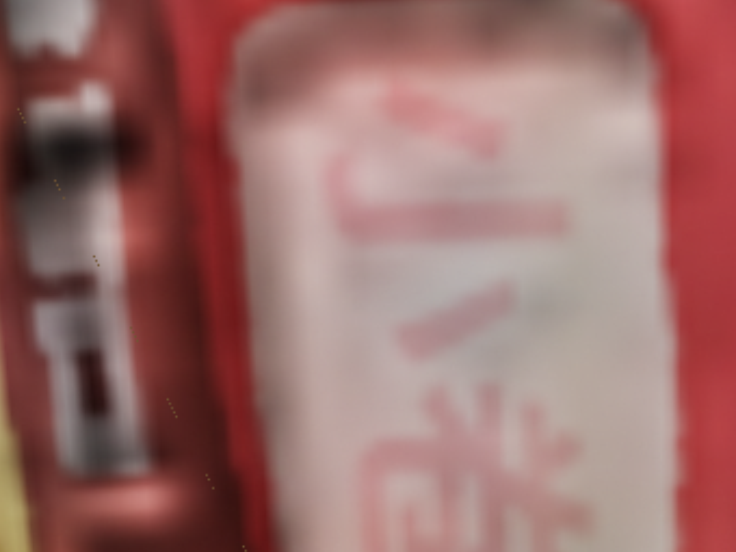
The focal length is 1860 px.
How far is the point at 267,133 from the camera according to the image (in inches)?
2.68

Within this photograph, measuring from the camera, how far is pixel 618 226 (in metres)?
0.069

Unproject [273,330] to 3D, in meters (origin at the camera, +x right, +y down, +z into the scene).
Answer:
(-0.004, 0.002, 0.070)

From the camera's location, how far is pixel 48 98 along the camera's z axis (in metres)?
0.067

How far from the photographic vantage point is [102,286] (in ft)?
0.226

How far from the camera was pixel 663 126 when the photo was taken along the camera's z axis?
2.70 inches

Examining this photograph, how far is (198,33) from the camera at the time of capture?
0.220 feet

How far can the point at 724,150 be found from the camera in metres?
0.069

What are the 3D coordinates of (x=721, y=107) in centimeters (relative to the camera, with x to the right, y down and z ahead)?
(1.3, -0.6, 6.8)

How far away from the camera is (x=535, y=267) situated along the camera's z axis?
6.9 centimetres

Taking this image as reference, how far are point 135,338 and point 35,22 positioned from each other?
0.012m

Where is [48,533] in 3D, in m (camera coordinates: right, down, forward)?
(-0.012, 0.010, 0.071)

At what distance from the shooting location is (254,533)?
0.071 metres
